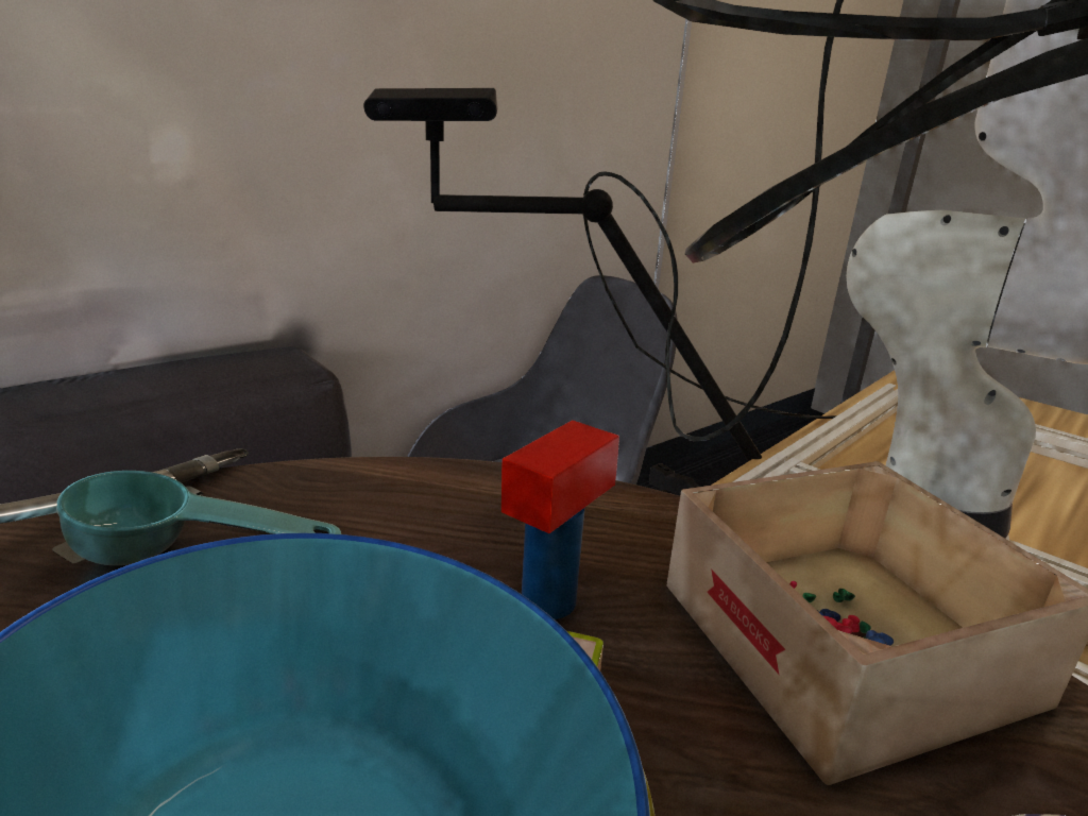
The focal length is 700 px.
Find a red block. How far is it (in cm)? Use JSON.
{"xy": [531, 487], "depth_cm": 32.3}
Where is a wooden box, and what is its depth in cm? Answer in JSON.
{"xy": [969, 619], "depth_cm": 35.8}
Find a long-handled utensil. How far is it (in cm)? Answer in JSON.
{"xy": [203, 466], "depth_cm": 47.0}
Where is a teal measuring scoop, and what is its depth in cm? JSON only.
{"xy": [145, 516], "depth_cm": 41.1}
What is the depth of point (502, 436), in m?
1.99
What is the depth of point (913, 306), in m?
0.60
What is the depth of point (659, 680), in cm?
32.8
